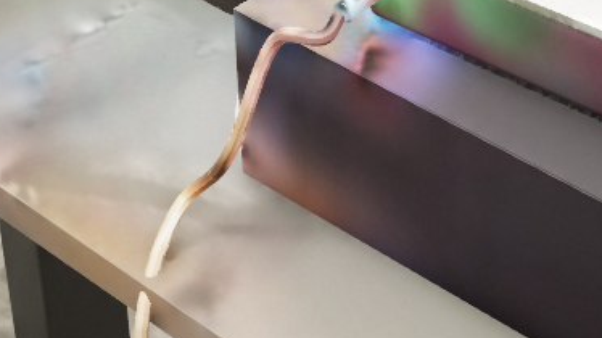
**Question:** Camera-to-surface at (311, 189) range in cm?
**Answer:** 96.9 cm

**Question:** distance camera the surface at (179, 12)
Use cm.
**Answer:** 110.8 cm

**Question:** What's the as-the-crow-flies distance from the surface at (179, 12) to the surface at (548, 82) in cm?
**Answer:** 28.4 cm

